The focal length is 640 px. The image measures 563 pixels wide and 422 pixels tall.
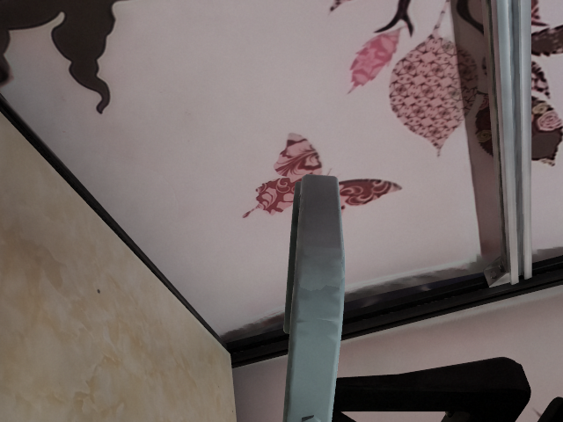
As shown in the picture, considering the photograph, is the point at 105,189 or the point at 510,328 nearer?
the point at 105,189

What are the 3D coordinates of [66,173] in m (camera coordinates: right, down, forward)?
(-0.209, -0.036, 0.626)

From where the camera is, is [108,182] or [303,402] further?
[108,182]

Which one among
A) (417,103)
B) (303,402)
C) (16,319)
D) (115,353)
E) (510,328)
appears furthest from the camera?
(510,328)

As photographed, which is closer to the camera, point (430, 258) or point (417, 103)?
point (417, 103)

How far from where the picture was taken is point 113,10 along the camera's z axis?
0.53 m

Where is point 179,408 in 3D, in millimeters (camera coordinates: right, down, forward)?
(-109, 210, 684)

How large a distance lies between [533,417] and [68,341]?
0.60 m

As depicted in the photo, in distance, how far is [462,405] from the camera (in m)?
0.22

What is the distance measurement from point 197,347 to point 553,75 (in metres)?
0.51

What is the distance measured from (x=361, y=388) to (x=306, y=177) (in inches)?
3.26

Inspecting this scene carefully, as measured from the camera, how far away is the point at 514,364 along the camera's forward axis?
0.23 m

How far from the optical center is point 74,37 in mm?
539

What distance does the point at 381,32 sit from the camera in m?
0.59

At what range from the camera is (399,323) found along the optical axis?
36.72 inches

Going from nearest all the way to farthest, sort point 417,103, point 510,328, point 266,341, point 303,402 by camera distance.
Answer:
point 303,402 < point 417,103 < point 510,328 < point 266,341

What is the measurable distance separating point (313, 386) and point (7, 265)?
1.287 ft

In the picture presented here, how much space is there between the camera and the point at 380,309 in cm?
93.1

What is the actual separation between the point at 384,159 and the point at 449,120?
8.5 cm

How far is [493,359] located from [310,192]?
11.2 cm

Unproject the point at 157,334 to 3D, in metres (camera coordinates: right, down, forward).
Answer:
(-0.132, 0.132, 0.687)

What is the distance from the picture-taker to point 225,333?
999mm

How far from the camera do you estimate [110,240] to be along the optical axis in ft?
2.11
